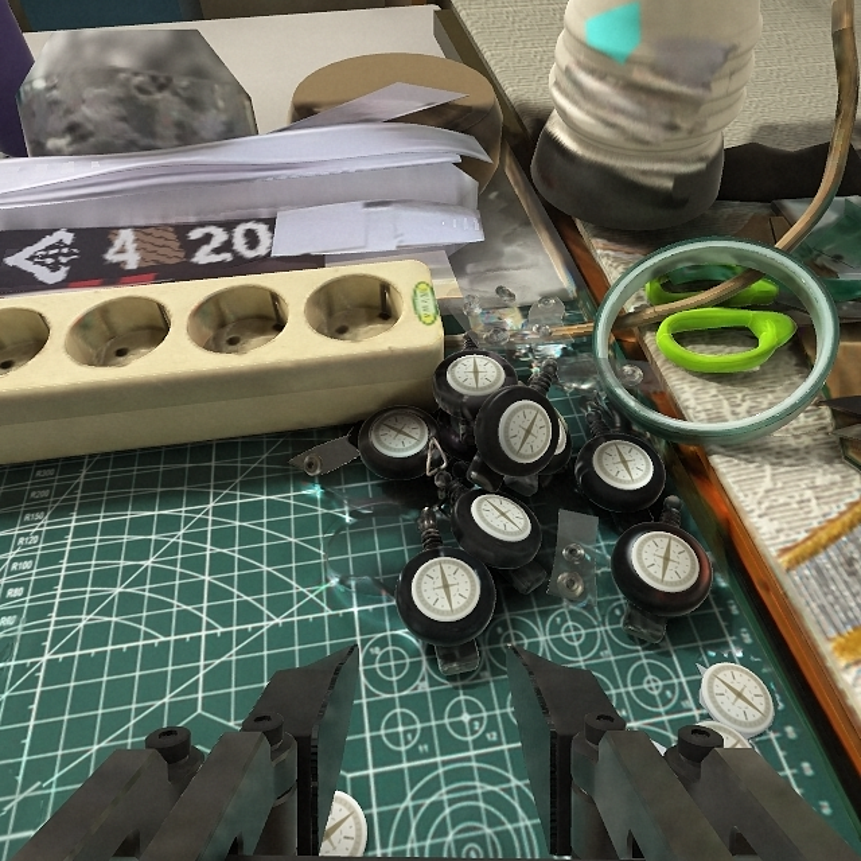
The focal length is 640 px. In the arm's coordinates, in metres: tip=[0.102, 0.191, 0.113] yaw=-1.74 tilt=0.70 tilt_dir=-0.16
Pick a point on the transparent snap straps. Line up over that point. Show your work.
Transparent snap straps: at (498, 332)
Going straight down, the gripper lands at: (432, 707)
Gap right in the image ~ 0.025 m
Gap up in the image ~ 0.121 m
Image right, in the arm's axes = (cos(yaw), sin(yaw)) = (cos(-1.74), sin(-1.74)) = (-0.168, -0.986)
Image up, in the arm's axes = (-sin(yaw), cos(yaw)) = (0.986, -0.168)
Move = gap right * image right + gap up * image up = 0.025 * (-0.168, -0.986) + 0.121 * (0.986, -0.168) = (0.115, -0.045) m
Goal = tip + move = (0.102, 0.191) + (0.115, -0.045) = (0.217, 0.146) m
Length of the move = sqrt(0.115**2 + (-0.045)**2) = 0.123 m
Lined up before the move (within 0.02 m)? 0.123 >= 0.02, so no
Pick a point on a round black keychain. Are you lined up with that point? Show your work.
Round black keychain: at (437, 579)
Going straight down, the gripper lands at: (432, 707)
Gap right in the image ~ 0.002 m
Gap up in the image ~ 0.035 m
Image right, in the arm's axes = (cos(yaw), sin(yaw)) = (cos(-1.74), sin(-1.74)) = (-0.168, -0.986)
Image up, in the arm's axes = (-sin(yaw), cos(yaw)) = (0.986, -0.168)
Move = gap right * image right + gap up * image up = 0.002 * (-0.168, -0.986) + 0.035 * (0.986, -0.168) = (0.034, -0.008) m
Goal = tip + move = (0.102, 0.191) + (0.034, -0.008) = (0.136, 0.183) m
Length of the move = sqrt(0.034**2 + (-0.008)**2) = 0.035 m
Lined up (within 0.02 m)? 0.035 >= 0.02, so no
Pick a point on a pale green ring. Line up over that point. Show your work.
Pale green ring: at (693, 431)
Going straight down, the gripper lands at: (432, 707)
Gap right in the image ~ 0.095 m
Gap up in the image ~ 0.088 m
Image right, in the arm's axes = (cos(yaw), sin(yaw)) = (cos(-1.74), sin(-1.74)) = (-0.168, -0.986)
Image up, in the arm's axes = (-sin(yaw), cos(yaw)) = (0.986, -0.168)
Move = gap right * image right + gap up * image up = 0.095 * (-0.168, -0.986) + 0.088 * (0.986, -0.168) = (0.071, -0.108) m
Goal = tip + move = (0.102, 0.191) + (0.071, -0.108) = (0.173, 0.083) m
Length of the move = sqrt(0.071**2 + (-0.108)**2) = 0.129 m
Lined up before the move (within 0.02 m)? 0.129 >= 0.02, so no
